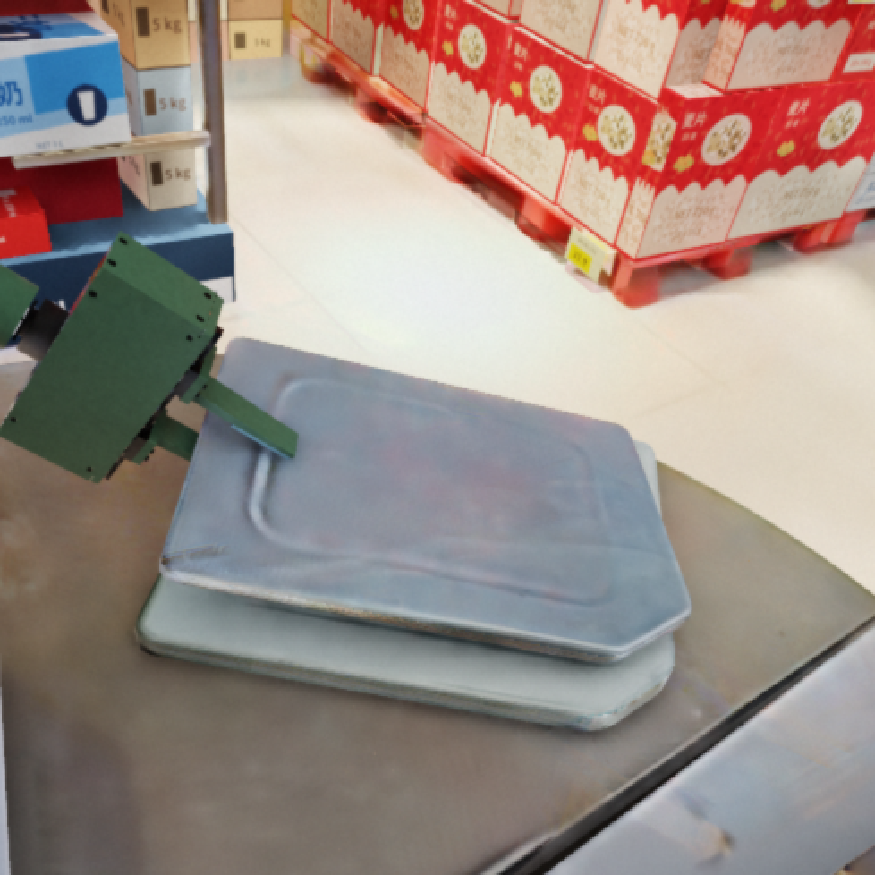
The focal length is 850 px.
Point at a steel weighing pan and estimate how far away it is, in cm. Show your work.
Pixel: (330, 526)
Opposite edges: (192, 456), (677, 564)
Span in pixels = sqrt((677 - 192)^2 + (564 - 456)^2) = 497 px
Physical span: about 34.7 cm
Distance from the camera = focal length * physical span / span in pixels = 850 * 34.7 / 497 = 59.3 cm
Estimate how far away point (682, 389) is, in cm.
224.2
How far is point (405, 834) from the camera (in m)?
0.491
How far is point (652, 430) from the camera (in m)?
2.101
